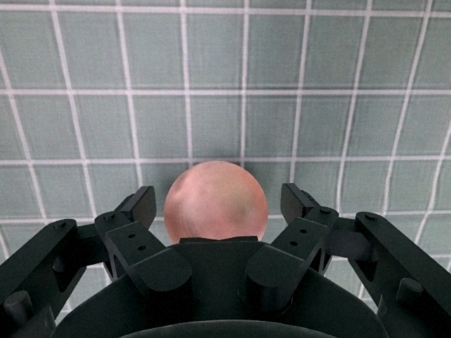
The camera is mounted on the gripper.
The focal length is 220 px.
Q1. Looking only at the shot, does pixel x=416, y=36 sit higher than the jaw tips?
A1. yes

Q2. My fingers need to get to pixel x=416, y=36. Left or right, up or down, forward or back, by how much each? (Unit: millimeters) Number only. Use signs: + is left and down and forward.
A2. [-130, -103, +17]

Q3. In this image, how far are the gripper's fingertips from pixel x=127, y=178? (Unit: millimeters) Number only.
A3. 70

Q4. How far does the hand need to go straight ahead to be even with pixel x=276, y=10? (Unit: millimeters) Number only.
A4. 16

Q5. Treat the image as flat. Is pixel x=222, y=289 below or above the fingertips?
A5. below

